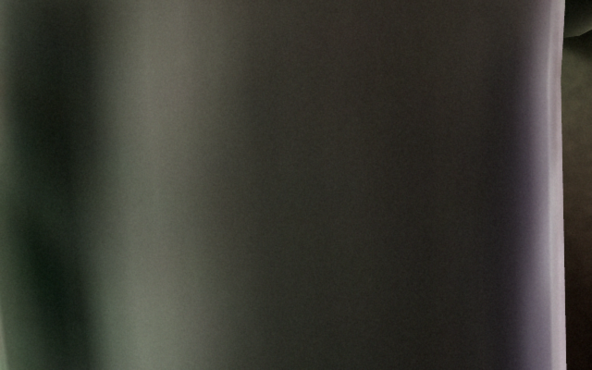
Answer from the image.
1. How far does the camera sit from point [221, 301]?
About 4.8 centimeters
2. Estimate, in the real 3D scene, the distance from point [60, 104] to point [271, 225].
About 1.9 centimeters
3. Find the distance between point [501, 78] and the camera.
About 5.2 centimeters
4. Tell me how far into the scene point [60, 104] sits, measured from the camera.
About 4.8 centimeters
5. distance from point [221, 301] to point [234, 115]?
About 1.4 centimeters
